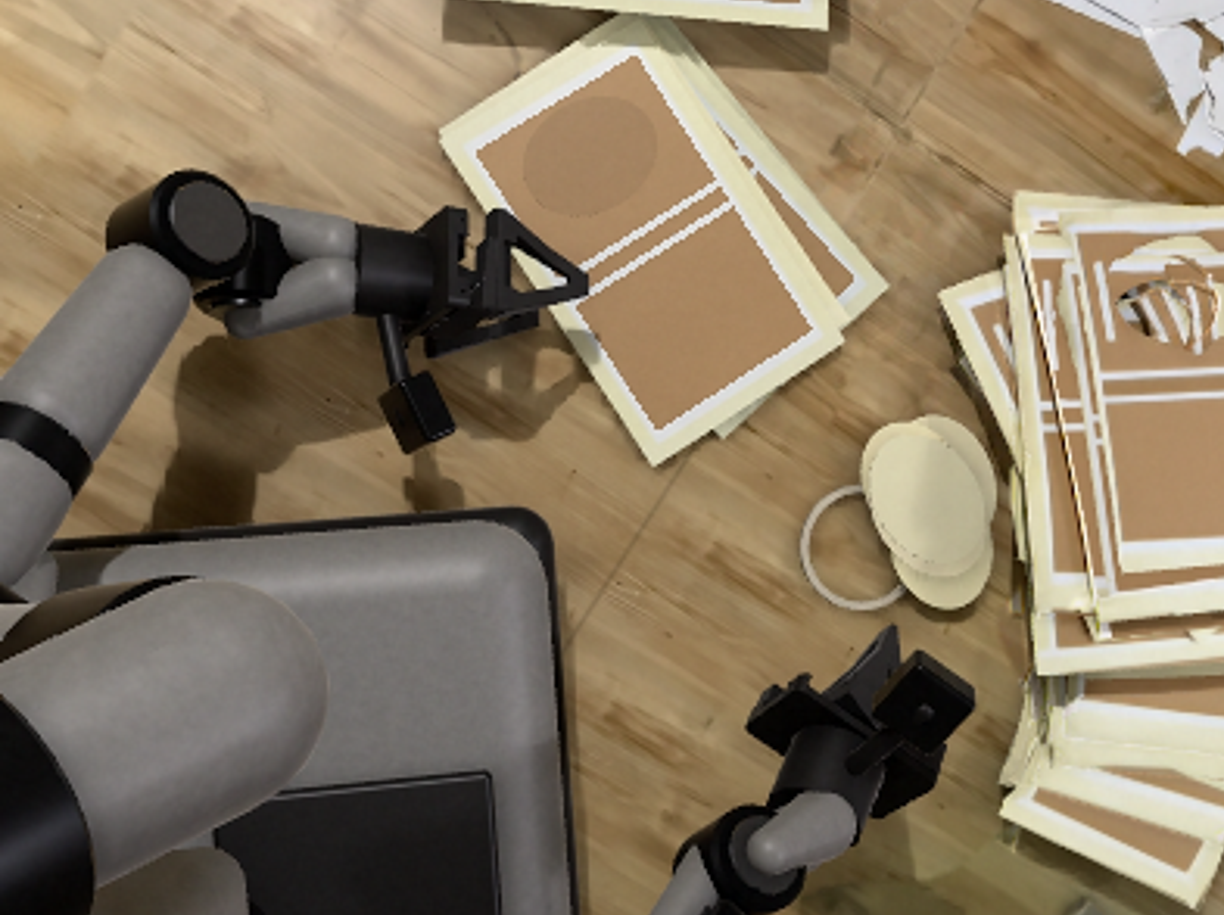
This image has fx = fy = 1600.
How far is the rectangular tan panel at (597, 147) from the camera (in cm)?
109.4
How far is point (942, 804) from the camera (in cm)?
113.4
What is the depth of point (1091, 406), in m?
1.099
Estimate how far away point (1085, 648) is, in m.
1.076
